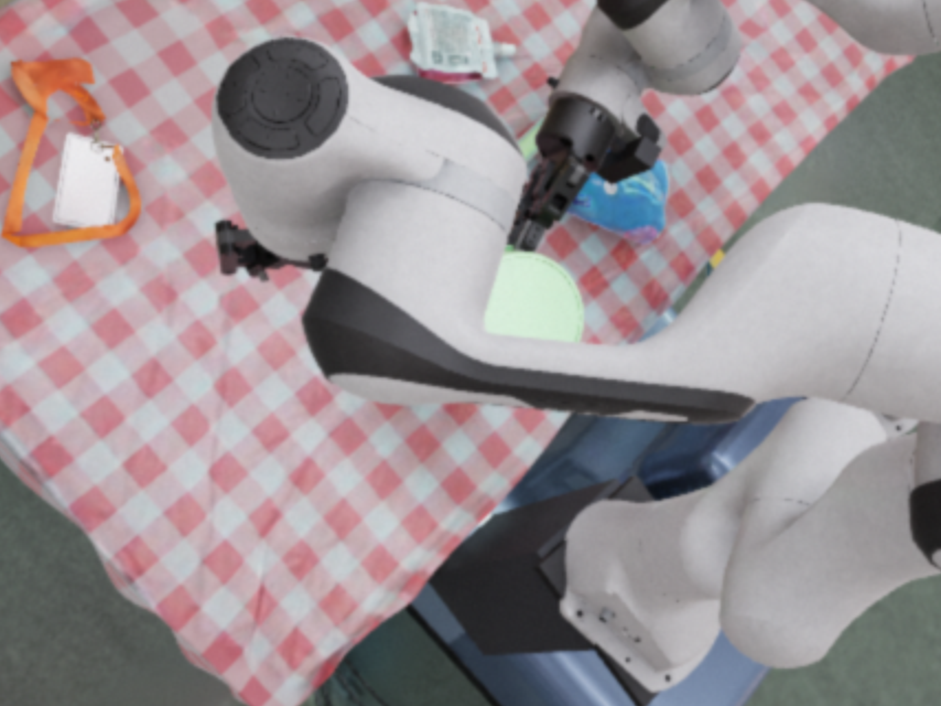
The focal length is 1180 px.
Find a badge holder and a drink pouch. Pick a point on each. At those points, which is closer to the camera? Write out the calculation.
Badge holder: pixel (82, 164), depth ≈ 118.0 cm
Drink pouch: pixel (455, 60), depth ≈ 137.4 cm
Depths: 118.0 < 137.4
Answer: badge holder
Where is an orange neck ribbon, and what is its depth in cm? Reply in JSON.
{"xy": [29, 76], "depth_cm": 117.1}
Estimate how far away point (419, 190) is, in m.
0.65
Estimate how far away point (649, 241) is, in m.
1.46
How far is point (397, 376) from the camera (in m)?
0.64
